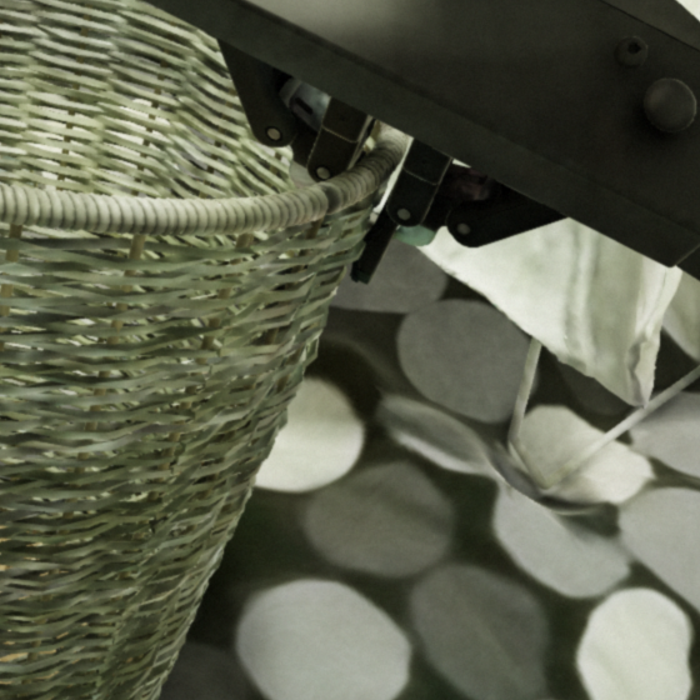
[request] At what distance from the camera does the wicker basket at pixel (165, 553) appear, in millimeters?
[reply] I'd estimate 435 mm.
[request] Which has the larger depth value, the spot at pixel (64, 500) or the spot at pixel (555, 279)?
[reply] The more distant is the spot at pixel (555, 279).
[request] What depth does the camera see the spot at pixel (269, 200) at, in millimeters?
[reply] That's 352 mm.
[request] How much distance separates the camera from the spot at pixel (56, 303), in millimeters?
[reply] Looks like 342 mm.
